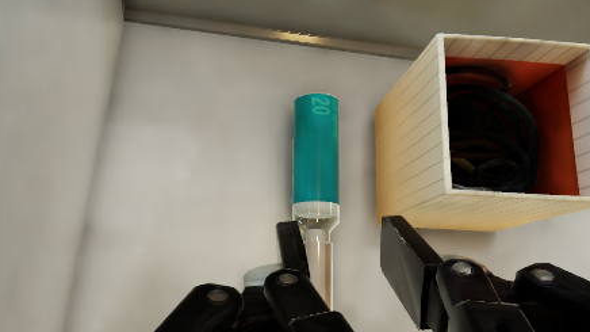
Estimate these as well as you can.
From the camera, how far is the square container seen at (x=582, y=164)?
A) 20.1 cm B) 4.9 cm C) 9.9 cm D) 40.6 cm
A) 20.1 cm
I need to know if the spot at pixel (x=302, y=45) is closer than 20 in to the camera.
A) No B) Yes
B) Yes
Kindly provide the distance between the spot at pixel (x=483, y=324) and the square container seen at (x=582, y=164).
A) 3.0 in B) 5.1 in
B) 5.1 in
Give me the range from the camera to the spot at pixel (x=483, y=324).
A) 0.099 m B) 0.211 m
A) 0.099 m
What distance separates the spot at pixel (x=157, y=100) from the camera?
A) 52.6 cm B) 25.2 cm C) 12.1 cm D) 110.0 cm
B) 25.2 cm
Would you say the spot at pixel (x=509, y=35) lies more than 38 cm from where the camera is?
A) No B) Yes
A) No
